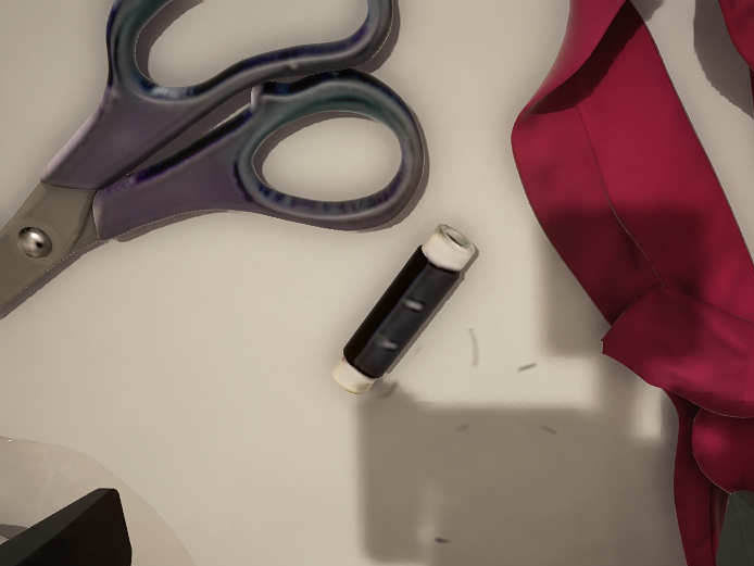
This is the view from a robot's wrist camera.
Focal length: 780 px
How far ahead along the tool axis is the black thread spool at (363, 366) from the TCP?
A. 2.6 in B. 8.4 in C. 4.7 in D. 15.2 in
C. 4.7 in
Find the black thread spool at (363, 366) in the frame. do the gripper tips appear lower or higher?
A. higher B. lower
B. lower
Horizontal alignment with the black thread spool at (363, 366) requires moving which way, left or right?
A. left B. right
A. left
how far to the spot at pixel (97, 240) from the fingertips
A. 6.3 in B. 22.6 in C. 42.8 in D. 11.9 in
A. 6.3 in
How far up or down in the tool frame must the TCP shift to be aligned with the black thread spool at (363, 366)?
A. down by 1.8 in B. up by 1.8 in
A. down by 1.8 in
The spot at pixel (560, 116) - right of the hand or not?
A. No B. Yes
B. Yes
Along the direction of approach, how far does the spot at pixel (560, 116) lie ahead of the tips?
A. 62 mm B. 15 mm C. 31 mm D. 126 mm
D. 126 mm
